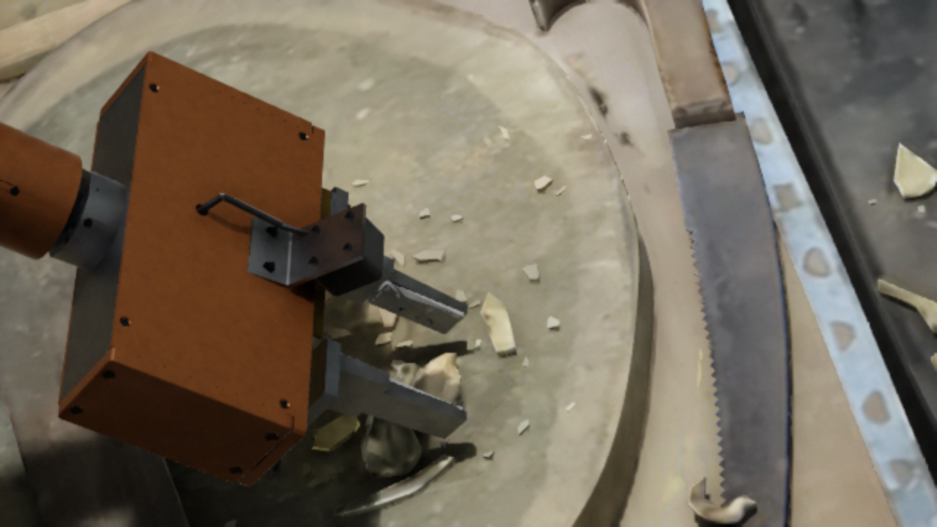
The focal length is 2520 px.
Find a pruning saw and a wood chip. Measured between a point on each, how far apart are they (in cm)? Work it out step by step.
Pruning saw: at (731, 281), depth ≈ 108.2 cm
Wood chip: at (921, 176), depth ≈ 111.0 cm
Gap in the image plane ≈ 9.8 cm
Depth gap = 111.0 − 108.2 = 2.8 cm
Distance = √(gap in the image plane² + depth gap²) = √(9.8² + 2.8²) = 10.2 cm
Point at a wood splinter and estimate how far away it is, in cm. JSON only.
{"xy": [495, 327], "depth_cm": 106.4}
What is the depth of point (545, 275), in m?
1.083
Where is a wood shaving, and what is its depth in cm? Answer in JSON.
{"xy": [703, 510], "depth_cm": 101.1}
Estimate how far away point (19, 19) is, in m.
1.330
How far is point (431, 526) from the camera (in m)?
1.015
